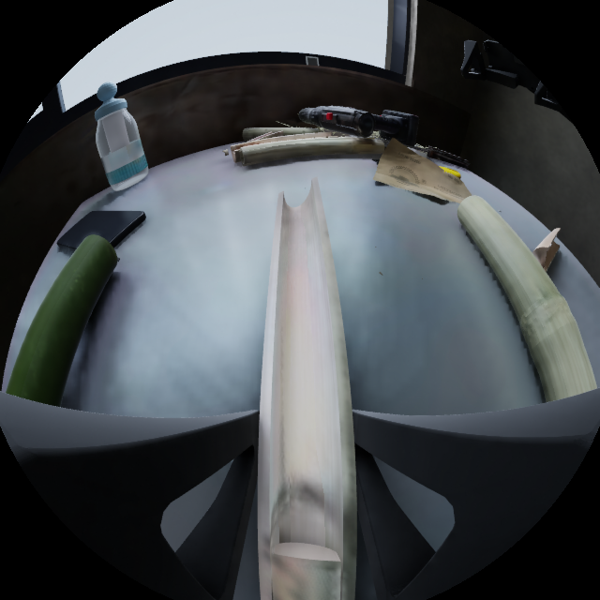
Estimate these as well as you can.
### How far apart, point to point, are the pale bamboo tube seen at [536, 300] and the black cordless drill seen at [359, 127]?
Somewhere around 364 mm.

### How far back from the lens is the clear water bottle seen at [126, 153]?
Close to 242 mm.

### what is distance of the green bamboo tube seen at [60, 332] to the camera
Somewhere near 76 mm.

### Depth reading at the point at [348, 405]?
Looks like 62 mm.

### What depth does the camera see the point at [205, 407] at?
Maybe 90 mm.

